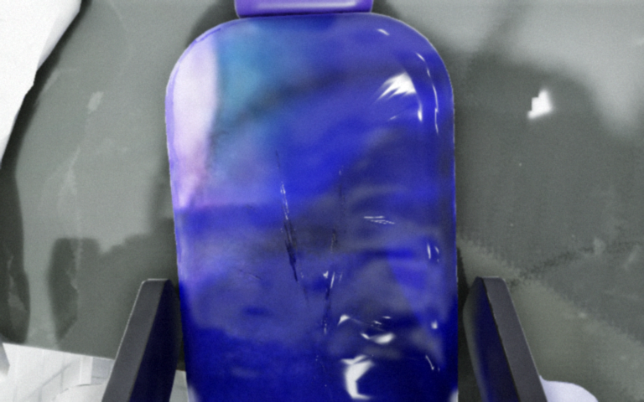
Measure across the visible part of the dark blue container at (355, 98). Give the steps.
True size ≈ 6.8 cm
Edge pixels: (173, 211), (455, 206)
Size in the image = √((455 − 173)² + (211 − 206)²) = 282 px
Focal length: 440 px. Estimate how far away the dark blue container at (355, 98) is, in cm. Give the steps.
Distance from the camera = focal length × true size / size in the image = 440 × 6.8 / 282 = 10.6 cm
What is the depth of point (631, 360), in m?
0.137
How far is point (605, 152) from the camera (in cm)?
13.2
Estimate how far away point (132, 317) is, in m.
0.105
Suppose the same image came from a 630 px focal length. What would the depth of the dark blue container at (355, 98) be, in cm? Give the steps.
Distance from the camera = focal length × true size / size in the image = 630 × 6.8 / 282 = 15.2 cm
